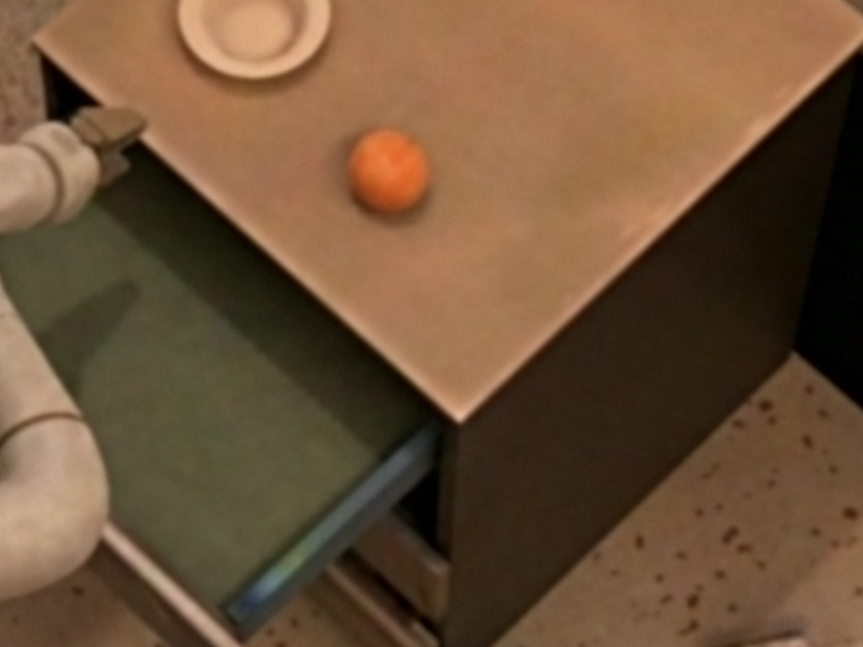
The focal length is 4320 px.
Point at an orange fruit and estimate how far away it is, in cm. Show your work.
Pixel: (382, 179)
Edge pixels: (388, 131), (388, 210)
Size in pixels = 210 - 131 = 79 px
Physical size ≈ 7.9 cm
Distance = focal length * physical size / size in pixels = 4320 * 7.9 / 79 = 432.0 cm
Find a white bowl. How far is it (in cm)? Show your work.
Pixel: (238, 19)
Edge pixels: (179, 12), (329, 12)
Size in pixels = 329 - 179 = 150 px
Physical size ≈ 15.5 cm
Distance = focal length * physical size / size in pixels = 4320 * 15.5 / 150 = 446.4 cm
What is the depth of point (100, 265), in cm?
458.4
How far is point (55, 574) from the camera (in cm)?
385.6
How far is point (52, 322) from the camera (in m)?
4.550
